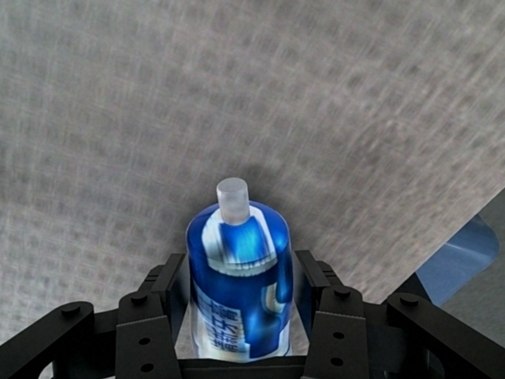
What move in the gripper's own frame would carry the fingertips to point (405, 286), in inches? Round it. Digits only. Positive means right and down and forward. (8, 5, 10)
By how much, and which way, is point (441, 365) off to the side of the gripper, in inches? Round it. Digits only. Positive means right. 8
How far forward, along the gripper's axis, is point (441, 365) from the tips of the jaws, in inches? Round it. Digits only. 7
